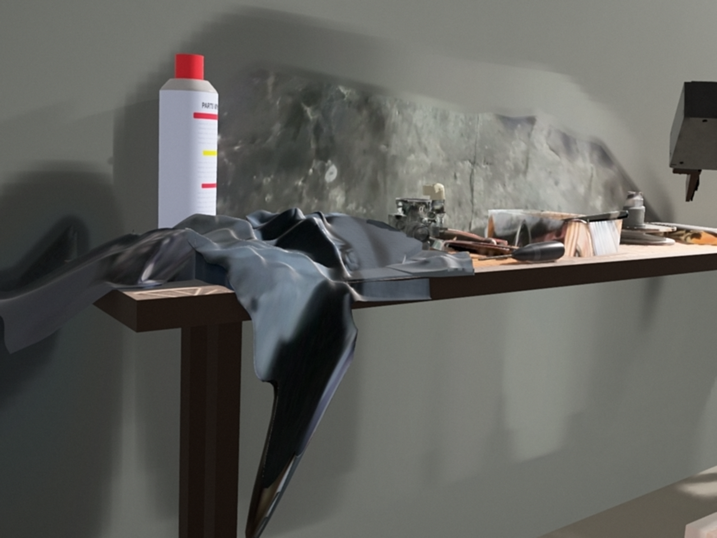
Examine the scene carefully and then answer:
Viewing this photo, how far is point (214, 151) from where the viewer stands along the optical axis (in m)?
0.919

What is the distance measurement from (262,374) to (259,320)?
1.99 inches

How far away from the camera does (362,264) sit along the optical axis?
930 mm

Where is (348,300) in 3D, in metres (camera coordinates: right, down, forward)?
(-0.011, 0.032, 0.811)

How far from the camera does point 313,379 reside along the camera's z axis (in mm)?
768

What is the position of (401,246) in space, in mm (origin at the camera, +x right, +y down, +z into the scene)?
(57, -29, 1033)

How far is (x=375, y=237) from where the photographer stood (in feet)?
3.398

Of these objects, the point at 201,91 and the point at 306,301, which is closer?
the point at 306,301

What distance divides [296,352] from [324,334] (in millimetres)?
38

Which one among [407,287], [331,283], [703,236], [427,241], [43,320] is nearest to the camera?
[43,320]

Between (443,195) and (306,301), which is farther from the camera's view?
(443,195)

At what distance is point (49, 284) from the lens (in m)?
0.791

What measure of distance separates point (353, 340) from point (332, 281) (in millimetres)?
74

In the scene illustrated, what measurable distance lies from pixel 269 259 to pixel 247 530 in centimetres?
26.6

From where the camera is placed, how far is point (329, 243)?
0.882 m

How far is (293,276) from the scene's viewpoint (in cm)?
78.5

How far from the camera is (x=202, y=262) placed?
799mm
